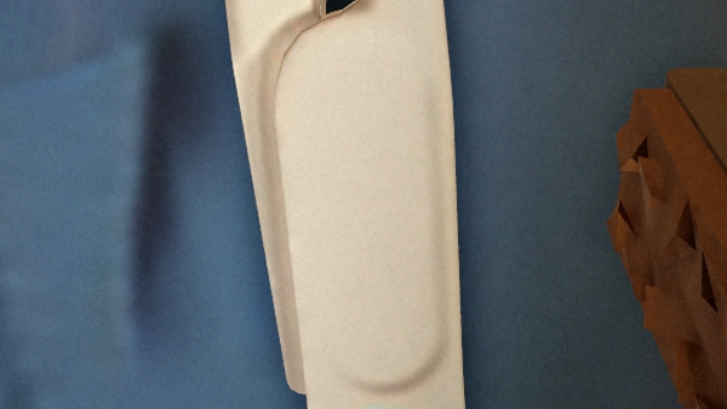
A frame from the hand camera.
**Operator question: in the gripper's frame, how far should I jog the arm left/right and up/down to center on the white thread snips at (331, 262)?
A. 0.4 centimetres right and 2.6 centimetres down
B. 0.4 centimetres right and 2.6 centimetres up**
A.

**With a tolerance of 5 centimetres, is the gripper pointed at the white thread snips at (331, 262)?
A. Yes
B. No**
A.

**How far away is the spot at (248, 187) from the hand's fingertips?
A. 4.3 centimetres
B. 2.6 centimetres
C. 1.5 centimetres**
A.

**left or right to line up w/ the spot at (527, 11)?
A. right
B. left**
A.

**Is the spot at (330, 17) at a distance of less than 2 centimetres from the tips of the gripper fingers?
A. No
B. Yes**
A.

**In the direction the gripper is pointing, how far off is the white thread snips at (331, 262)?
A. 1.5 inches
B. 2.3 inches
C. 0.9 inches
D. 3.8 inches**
C.

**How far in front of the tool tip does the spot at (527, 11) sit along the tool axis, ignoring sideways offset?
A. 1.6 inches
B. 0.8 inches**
A.

